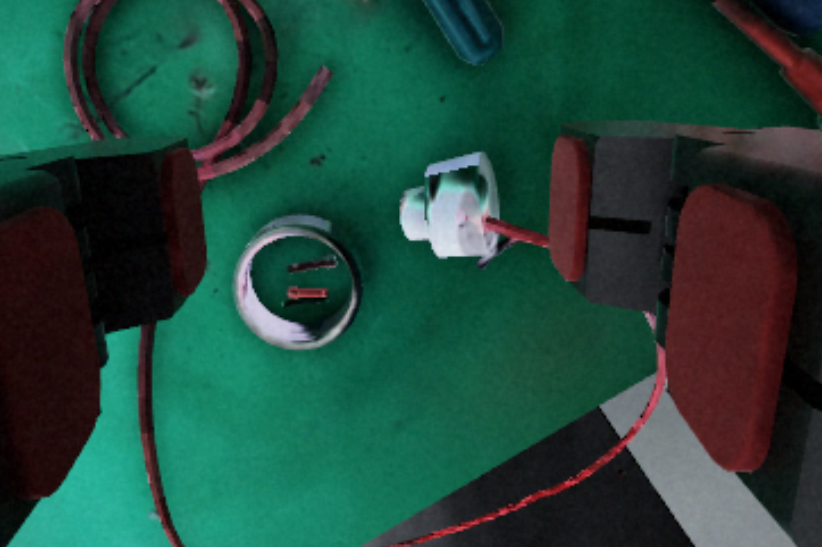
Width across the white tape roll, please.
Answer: About 5.1 cm
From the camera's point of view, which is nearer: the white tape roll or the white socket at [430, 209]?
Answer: The white socket
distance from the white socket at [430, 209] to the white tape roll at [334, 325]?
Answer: About 6.7 cm
